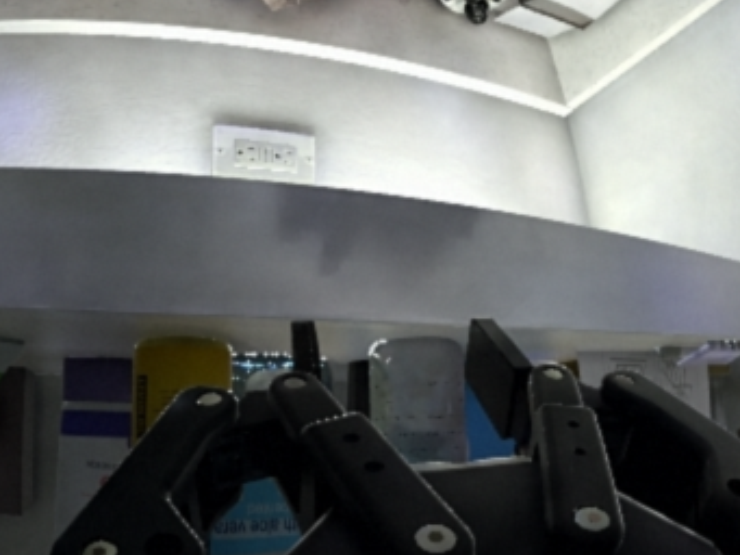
Need depth of the spot at pixel column 704, row 31 from the camera. (Unit: millimetres)
roughly 535 mm
Need depth of the spot at pixel column 294, row 168 from the camera. (Unit: millimetres)
roughly 563 mm
Need depth of the spot at pixel column 593, row 146 from the camera. (Unit: millimetres)
roughly 726 mm
Need depth of the spot at pixel column 161, row 224 from the camera. (Unit: millimetres)
roughly 194 mm
Need depth of the spot at pixel column 432, row 334 from the camera. (Unit: millimetres)
roughly 258 mm
Need depth of the spot at pixel column 144, row 380 from the camera. (Unit: millimetres)
roughly 220 mm
how far between the spot at pixel column 593, row 146 and the spot at pixel column 294, row 168
(Unit: millimetres)
roughly 436 mm
